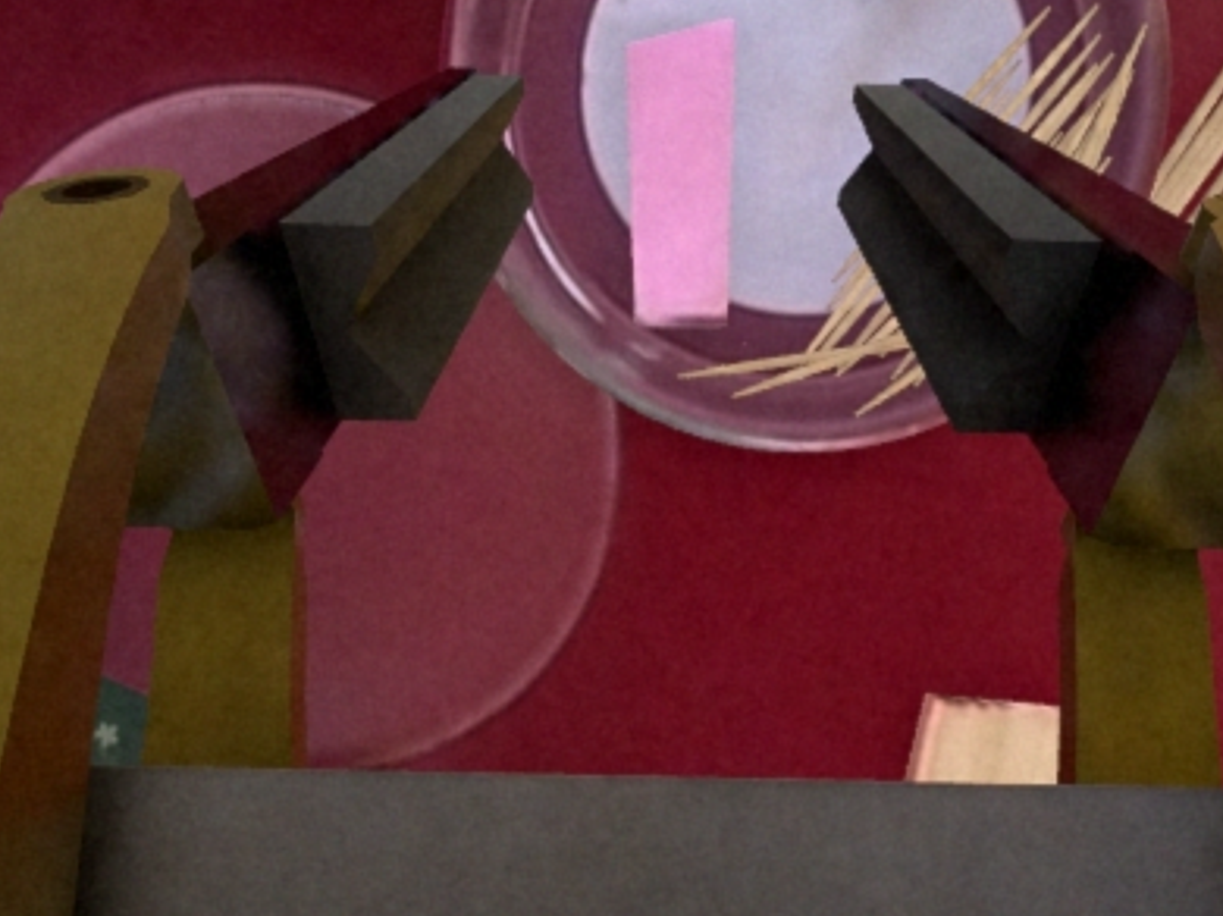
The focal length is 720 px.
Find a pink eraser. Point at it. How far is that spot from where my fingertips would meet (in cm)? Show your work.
Where the fingertips would meet: pixel (687, 132), depth ≈ 12.3 cm
Pink eraser: pixel (700, 86), depth ≈ 14.1 cm
Forward = object depth − fingertip depth = 14.1 − 12.3 = 1.8 cm
Right of the fingertips ≈ 0.3 cm
Down from the fingertips ≈ -1.7 cm
Distance = √(forward² + right² + down²) = √(1.8² + 0.3² + (-1.7)²) = 2.5 cm
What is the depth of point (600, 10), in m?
0.150
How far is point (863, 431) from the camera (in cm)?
15.0
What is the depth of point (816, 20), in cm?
15.1
